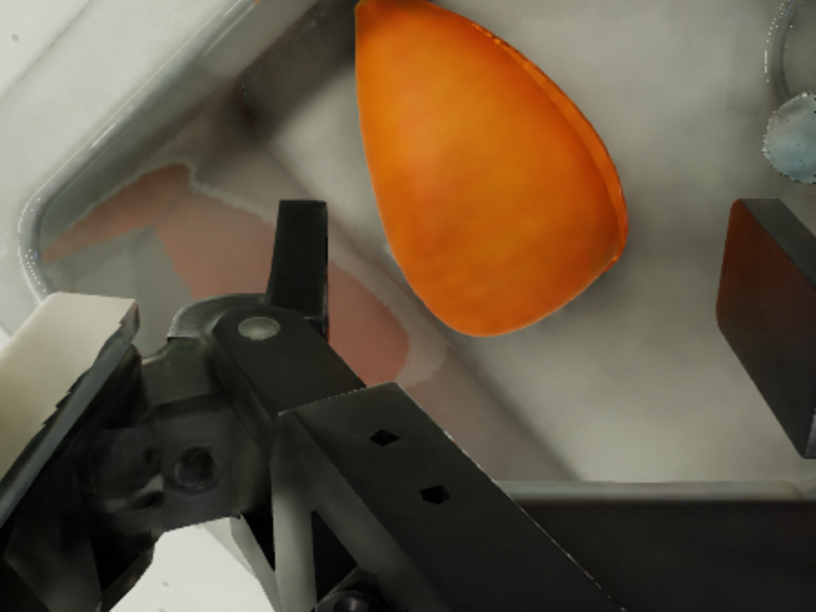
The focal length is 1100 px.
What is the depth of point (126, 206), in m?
0.195
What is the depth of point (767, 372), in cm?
15.1
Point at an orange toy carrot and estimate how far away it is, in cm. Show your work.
Pixel: (530, 179)
Opposite edges: (435, 5), (540, 320)
Apparent span = sqrt((540 - 435)^2 + (320 - 5)^2) = 332 px
Real span ≈ 6.2 cm
Depth = focal length * real span / apparent span = 1100 * 6.2 / 332 = 20.5 cm
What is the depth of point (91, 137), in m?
0.159
